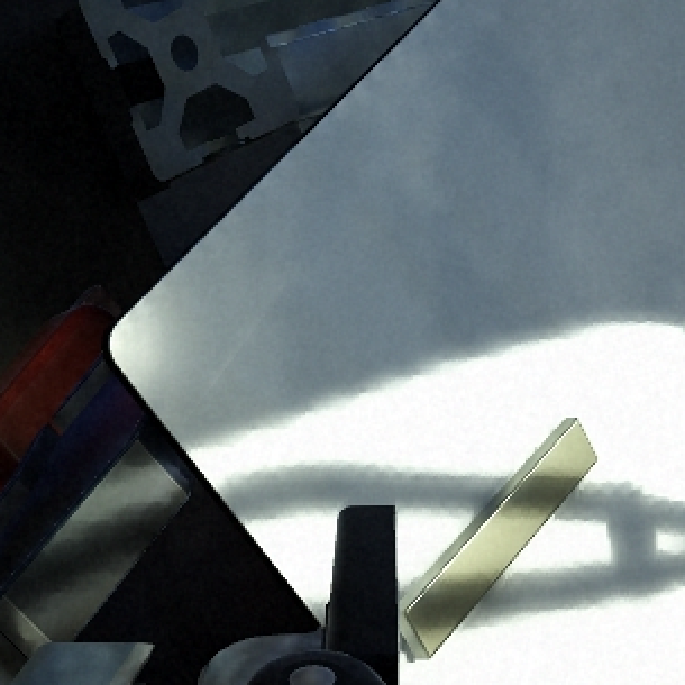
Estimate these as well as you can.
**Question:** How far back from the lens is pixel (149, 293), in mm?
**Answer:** About 197 mm

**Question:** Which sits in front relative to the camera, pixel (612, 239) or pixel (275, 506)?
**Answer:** Pixel (275, 506)

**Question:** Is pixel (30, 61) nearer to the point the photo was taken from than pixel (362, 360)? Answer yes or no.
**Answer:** No

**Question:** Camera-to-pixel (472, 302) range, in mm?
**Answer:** About 241 mm

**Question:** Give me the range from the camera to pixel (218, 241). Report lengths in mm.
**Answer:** About 206 mm

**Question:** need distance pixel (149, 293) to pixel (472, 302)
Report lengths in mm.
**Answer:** About 67 mm

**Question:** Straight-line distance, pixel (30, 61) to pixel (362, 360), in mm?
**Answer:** About 95 mm

